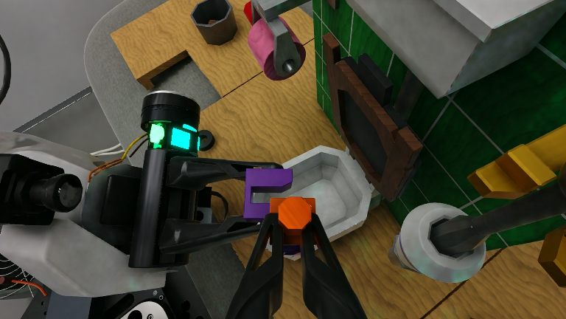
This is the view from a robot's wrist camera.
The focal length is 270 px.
### Which of these is closer to the viewer: point (48, 58) or point (263, 293)? Reply in plain English.
I'd say point (263, 293).

### Checking: how far is the rod at (549, 205) from the bin at (225, 11)? I need it in cm. Reply in plain English.
About 41.8 centimeters.

### Tell me the distance between point (92, 275) and point (263, 293). I need it in cm. Reply in plain English.
13.3 centimeters or so.

### i need the depth for the bin at (225, 11)
I need it in cm. Reply in plain English.
Close to 37.8 centimeters.

